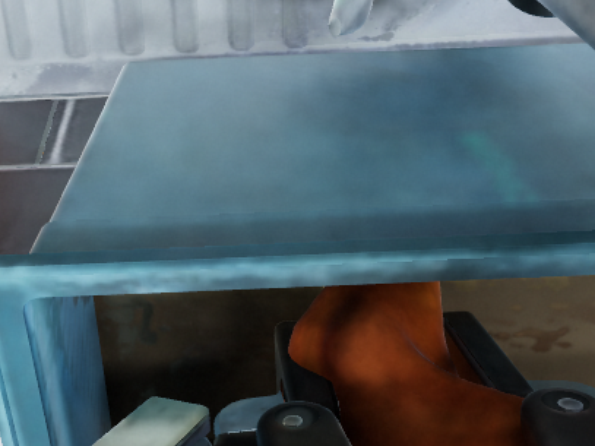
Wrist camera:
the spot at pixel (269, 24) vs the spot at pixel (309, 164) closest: spot at pixel (309, 164)
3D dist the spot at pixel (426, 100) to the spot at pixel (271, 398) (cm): 9.6
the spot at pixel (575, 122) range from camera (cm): 19.6
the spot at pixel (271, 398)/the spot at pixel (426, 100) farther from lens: spot at pixel (426, 100)
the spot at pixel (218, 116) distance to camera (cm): 20.0
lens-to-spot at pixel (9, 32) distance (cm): 27.9
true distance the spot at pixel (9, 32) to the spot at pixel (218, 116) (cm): 11.6
